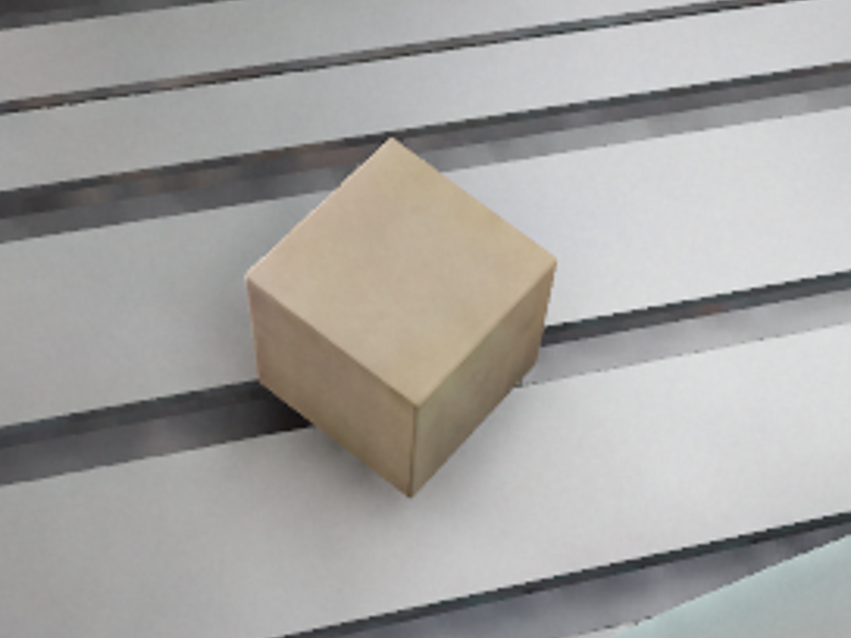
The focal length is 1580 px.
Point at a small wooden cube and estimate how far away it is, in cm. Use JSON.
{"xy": [386, 264], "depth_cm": 21.0}
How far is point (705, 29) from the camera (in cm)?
27.3
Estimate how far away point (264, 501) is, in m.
0.227
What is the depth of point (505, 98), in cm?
26.2
